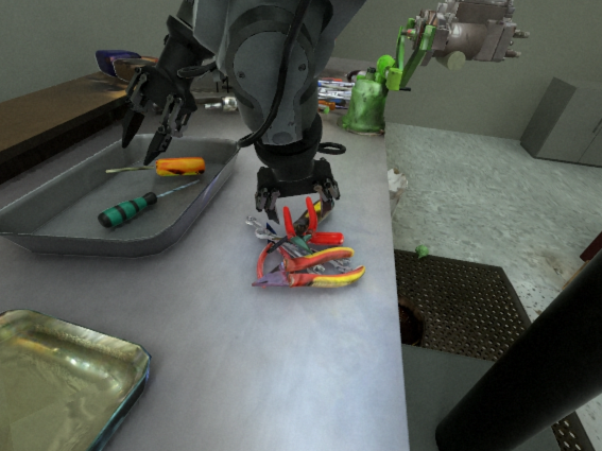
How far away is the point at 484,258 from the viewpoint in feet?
5.991

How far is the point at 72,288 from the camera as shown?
1.305 ft

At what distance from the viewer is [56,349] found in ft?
1.077

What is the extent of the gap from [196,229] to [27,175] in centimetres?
38.2

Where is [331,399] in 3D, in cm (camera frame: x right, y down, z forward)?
(3.2, 17.9, 30.7)

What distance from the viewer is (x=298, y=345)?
0.353m

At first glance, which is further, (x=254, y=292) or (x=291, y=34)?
(x=254, y=292)

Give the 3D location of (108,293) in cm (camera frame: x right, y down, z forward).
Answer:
(-24.7, 8.8, 39.5)

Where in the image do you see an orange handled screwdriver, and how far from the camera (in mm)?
[168, 165], 588 mm

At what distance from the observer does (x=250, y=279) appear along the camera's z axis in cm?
42.8

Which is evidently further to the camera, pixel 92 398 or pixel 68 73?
pixel 68 73

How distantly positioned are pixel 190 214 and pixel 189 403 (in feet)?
0.919

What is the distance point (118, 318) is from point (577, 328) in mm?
631

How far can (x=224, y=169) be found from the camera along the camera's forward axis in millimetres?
587

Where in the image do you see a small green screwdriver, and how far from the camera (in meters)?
(105, 218), 0.468 meters

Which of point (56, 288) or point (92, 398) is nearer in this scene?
point (92, 398)

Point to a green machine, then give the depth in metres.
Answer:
(365, 116), 0.877 metres

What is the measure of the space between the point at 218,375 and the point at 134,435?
8.4 centimetres

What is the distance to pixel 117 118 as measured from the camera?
839mm

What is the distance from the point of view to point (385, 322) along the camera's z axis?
1.265 ft
